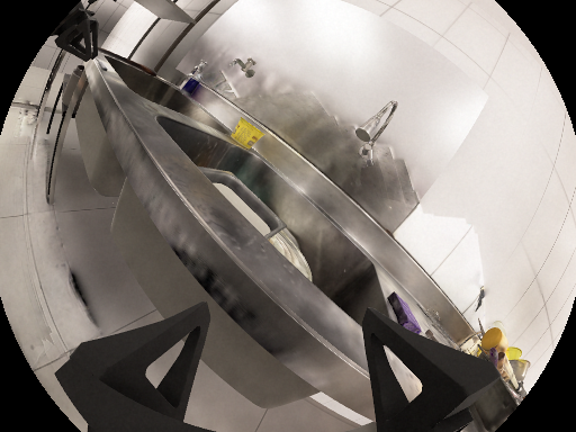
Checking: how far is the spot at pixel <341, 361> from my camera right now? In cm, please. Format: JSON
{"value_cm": 13.9}
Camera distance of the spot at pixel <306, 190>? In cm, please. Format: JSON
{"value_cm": 85.5}
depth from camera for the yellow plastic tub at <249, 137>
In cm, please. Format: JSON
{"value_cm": 72.8}
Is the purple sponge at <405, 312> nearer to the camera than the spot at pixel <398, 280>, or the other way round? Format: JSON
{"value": "purple sponge at <405, 312>"}
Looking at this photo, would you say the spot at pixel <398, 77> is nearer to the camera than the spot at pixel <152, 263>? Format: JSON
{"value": false}
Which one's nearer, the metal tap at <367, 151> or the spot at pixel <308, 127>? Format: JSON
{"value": "metal tap at <367, 151>"}
